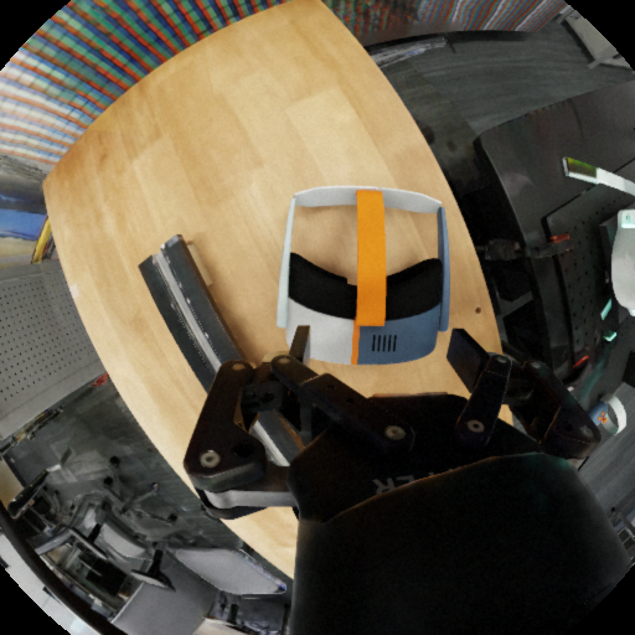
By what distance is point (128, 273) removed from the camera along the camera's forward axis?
33.9cm

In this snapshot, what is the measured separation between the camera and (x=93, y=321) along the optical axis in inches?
14.20

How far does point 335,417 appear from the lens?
8.0 cm

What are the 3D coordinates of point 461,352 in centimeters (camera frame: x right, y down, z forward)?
(7.9, 1.9, 13.7)

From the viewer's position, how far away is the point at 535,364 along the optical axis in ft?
0.336

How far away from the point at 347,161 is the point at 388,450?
0.319 m

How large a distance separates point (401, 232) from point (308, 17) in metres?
0.368

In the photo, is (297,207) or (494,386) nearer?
(494,386)

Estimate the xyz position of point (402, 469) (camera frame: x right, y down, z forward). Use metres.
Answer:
(0.023, 0.040, 0.064)

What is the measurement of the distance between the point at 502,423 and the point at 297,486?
70 millimetres

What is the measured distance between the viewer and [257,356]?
14.02 inches

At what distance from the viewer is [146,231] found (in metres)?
0.323

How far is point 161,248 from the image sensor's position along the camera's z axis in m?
0.270

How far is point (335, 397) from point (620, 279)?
1.605ft

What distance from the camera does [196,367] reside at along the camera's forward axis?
0.302 meters

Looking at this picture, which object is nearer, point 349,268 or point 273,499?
point 273,499
